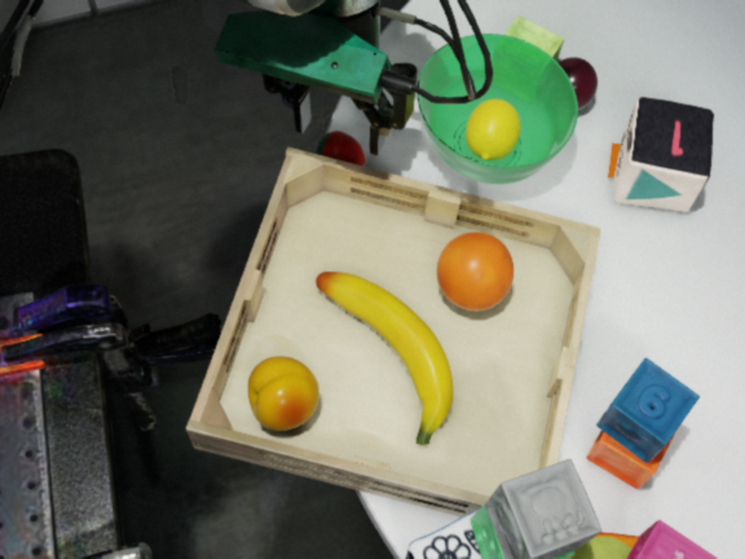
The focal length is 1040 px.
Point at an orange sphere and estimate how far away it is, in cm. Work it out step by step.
Location: (467, 260)
Edge pixels: (474, 231), (474, 310)
Apparent span = 310 - 231 = 79 px
Real span ≈ 7.0 cm
Distance from the camera = focal length · real span / apparent span = 1040 · 7.0 / 79 = 92.2 cm
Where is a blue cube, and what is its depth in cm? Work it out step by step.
Location: (638, 406)
Edge pixels: (623, 445), (673, 376)
Apparent span = √((673 - 623)² + (445 - 376)²) = 85 px
Real span ≈ 7.4 cm
Distance from the camera = focal length · real span / apparent span = 1040 · 7.4 / 85 = 90.5 cm
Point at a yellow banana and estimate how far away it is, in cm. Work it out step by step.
Location: (406, 331)
Edge pixels: (353, 274), (444, 418)
Apparent span = √((444 - 353)² + (418 - 274)²) = 170 px
Real span ≈ 15.4 cm
Distance from the camera = focal length · real span / apparent span = 1040 · 15.4 / 170 = 94.2 cm
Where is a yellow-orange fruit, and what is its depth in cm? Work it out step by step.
Location: (294, 396)
Edge pixels: (283, 356), (283, 430)
Apparent span = 430 - 356 = 74 px
Real span ≈ 6.2 cm
Distance from the camera = focal length · real span / apparent span = 1040 · 6.2 / 74 = 87.1 cm
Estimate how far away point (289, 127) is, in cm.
189.5
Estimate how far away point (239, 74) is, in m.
1.93
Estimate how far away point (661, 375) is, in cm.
84.6
